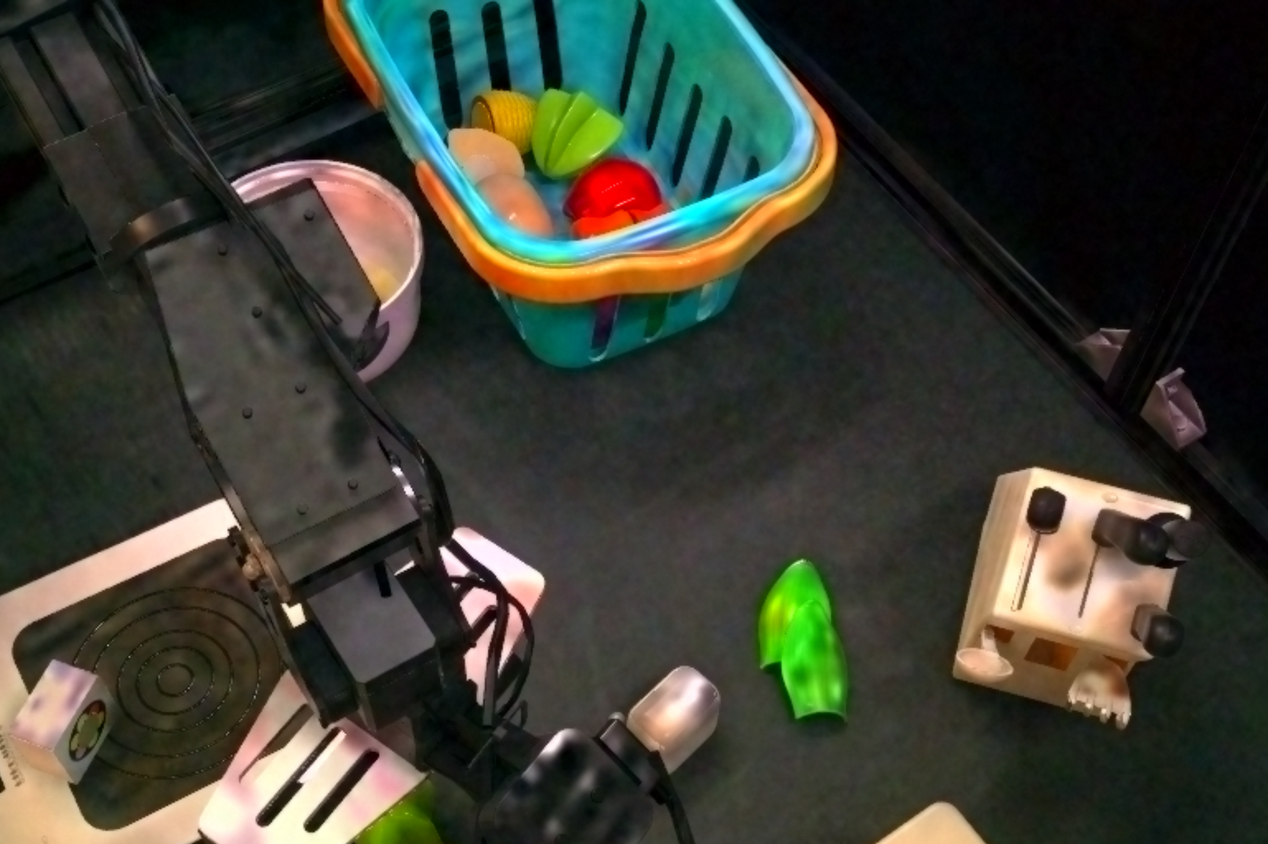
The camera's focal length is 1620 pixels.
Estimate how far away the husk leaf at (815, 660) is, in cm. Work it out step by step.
True size ≈ 3.2 cm
Endpoints: (781, 660), (845, 660)
Size in the image = 845 − 781 = 64 px
Distance = focal length × true size ÷ size in the image = 1620 × 3.2 ÷ 64 = 81.0 cm
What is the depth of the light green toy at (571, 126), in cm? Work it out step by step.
True size ≈ 4.8 cm
Endpoints: (540, 167), (593, 100)
Size in the image = √((593 − 540)² + (167 − 100)²) = 85 px
Distance = focal length × true size ÷ size in the image = 1620 × 4.8 ÷ 85 = 91.5 cm
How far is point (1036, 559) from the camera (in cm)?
67.5
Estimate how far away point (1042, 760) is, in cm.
75.6
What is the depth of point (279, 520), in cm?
46.8
